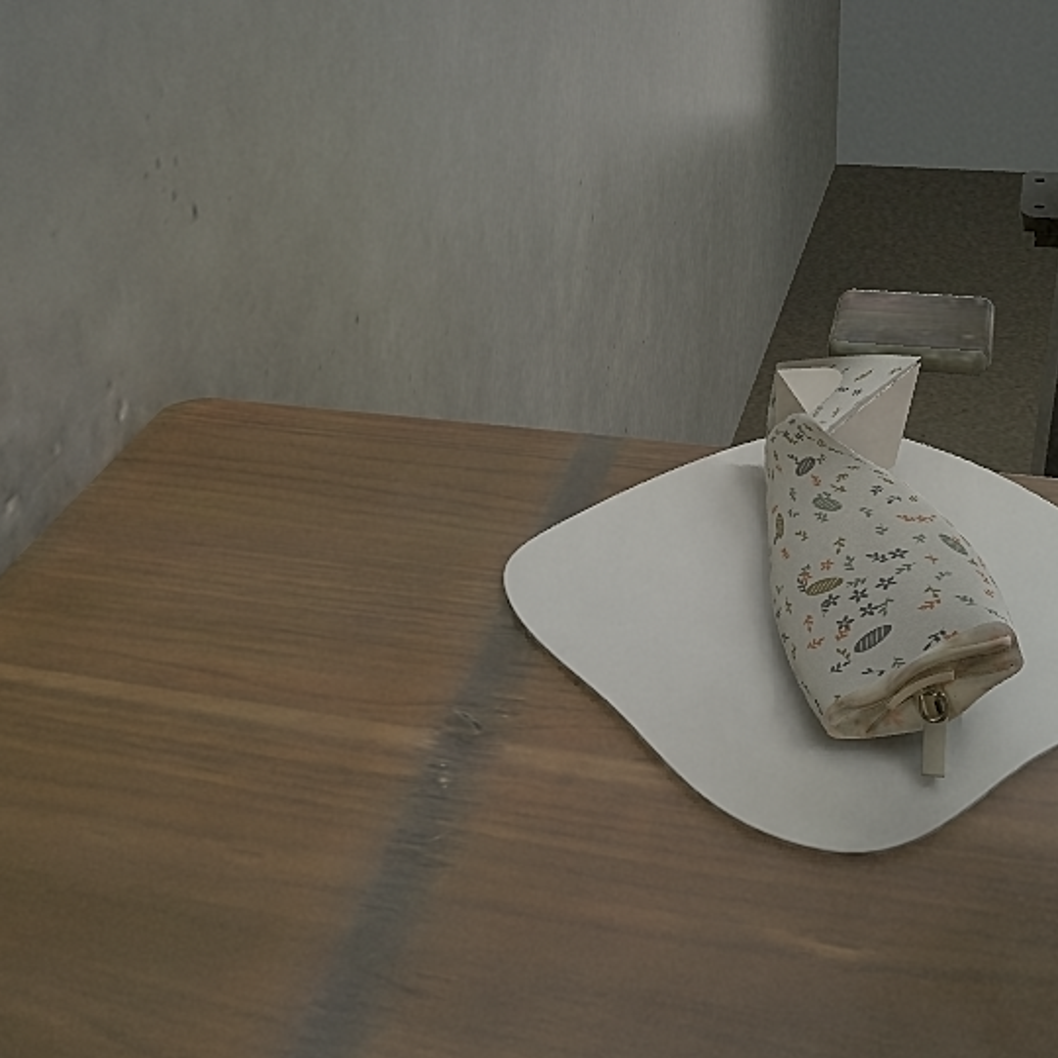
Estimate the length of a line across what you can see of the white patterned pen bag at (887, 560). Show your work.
Real size ~ 7.7 cm
Edge pixels: (771, 601), (962, 534)
Size in pixels = sqrt((962 - 771)**2 + (601 - 534)**2) = 202 px
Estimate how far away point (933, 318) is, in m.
0.86
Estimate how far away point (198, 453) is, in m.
0.74
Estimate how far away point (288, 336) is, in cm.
90.2
